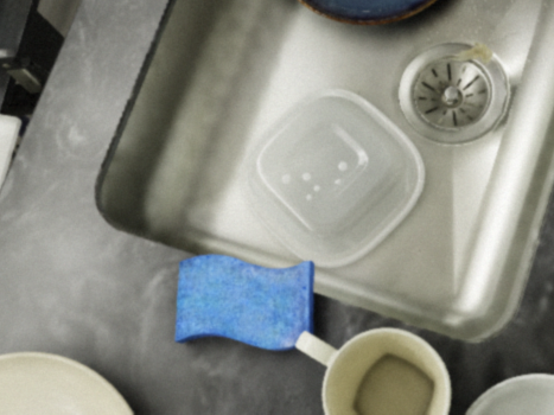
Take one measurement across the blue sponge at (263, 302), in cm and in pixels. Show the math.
Physical size ≈ 11.7 cm
Opposite edges: (176, 297), (313, 306)
Size in the image = √((313 - 176)² + (306 - 297)²) = 137 px
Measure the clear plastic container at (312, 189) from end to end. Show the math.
Physical size ≈ 17.6 cm
Opposite edges: (274, 235), (390, 119)
Size in the image = √((390 - 274)² + (235 - 119)²) = 164 px
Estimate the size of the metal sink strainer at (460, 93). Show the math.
Physical size ≈ 8.2 cm
Opposite edges: (414, 93), (489, 93)
Size in the image = 489 - 414 = 75 px
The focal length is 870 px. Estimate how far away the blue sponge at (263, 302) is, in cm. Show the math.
Distance from the camera = focal length · physical size / size in the image = 870 · 11.7 / 137 = 74.3 cm
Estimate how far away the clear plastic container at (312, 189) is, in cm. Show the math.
Distance from the camera = focal length · physical size / size in the image = 870 · 17.6 / 164 = 93.4 cm
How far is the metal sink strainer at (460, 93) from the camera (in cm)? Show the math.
Distance from the camera = focal length · physical size / size in the image = 870 · 8.2 / 75 = 95.1 cm
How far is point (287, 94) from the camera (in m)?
0.960
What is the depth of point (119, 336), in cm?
76.2
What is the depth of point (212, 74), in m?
0.964
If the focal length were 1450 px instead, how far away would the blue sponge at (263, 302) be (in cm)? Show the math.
Distance from the camera = focal length · physical size / size in the image = 1450 · 11.7 / 137 = 123.8 cm
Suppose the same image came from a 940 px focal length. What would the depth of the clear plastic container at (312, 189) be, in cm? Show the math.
Distance from the camera = focal length · physical size / size in the image = 940 · 17.6 / 164 = 100.9 cm
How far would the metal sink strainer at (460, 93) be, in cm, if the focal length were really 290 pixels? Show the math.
Distance from the camera = focal length · physical size / size in the image = 290 · 8.2 / 75 = 31.7 cm
